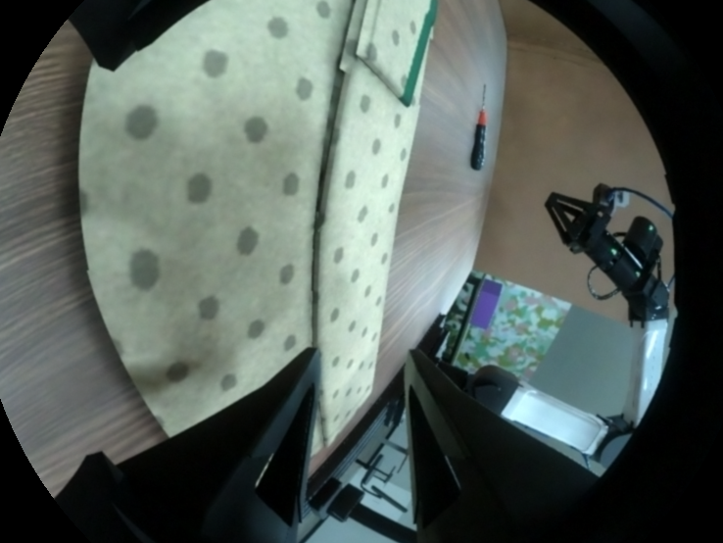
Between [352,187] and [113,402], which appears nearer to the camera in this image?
[113,402]

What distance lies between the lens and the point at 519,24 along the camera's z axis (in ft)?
1.327

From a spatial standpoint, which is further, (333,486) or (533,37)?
(533,37)

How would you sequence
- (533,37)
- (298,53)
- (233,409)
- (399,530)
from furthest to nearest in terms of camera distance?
(533,37)
(399,530)
(298,53)
(233,409)

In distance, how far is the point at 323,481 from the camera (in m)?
0.224

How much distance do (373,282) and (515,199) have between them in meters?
0.733

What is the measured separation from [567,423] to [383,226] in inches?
16.43

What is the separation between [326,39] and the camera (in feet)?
0.244

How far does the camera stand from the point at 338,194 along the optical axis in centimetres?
11.3

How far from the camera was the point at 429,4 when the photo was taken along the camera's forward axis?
0.102 m

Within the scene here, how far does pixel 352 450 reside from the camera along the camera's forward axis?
266mm

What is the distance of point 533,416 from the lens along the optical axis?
30.8 cm

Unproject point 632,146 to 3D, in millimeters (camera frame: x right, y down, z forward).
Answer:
(776, -356, 421)

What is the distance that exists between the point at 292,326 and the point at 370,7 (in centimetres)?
14.4

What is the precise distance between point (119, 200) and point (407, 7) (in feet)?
0.487

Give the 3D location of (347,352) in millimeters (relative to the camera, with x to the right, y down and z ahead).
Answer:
(-10, 55, 176)

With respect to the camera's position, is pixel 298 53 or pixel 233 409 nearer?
pixel 233 409

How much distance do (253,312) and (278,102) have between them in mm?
75

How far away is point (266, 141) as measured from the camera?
0.247ft

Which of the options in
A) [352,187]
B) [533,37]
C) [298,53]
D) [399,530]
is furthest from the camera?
[533,37]

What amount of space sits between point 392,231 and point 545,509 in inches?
6.73

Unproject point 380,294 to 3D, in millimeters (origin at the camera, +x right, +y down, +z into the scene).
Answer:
(14, 17, 197)

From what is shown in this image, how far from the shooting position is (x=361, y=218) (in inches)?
5.48
